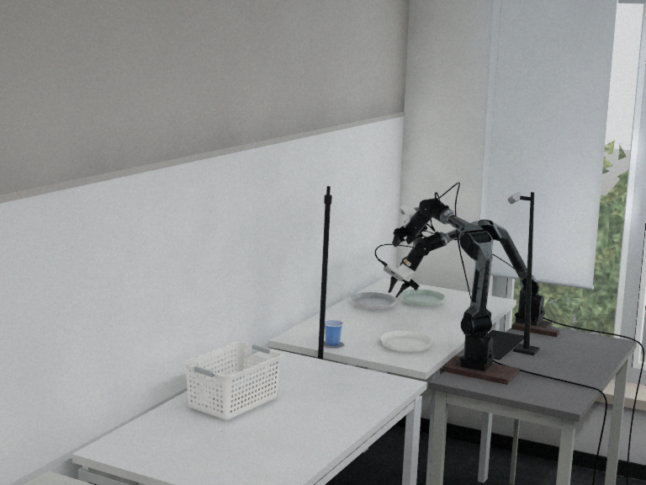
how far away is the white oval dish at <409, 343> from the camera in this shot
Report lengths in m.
The depth of the white oval dish at <409, 343> is 3.66 metres.

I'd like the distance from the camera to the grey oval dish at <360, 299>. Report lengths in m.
Looking through the camera, the grey oval dish at <360, 299> is about 4.18 metres away.

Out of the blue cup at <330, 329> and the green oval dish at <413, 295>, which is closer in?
Of the blue cup at <330, 329> and the green oval dish at <413, 295>, the lower depth value goes to the blue cup.

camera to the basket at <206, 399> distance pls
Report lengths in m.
Measured from the camera, the basket at <206, 399> is 2.97 metres away.

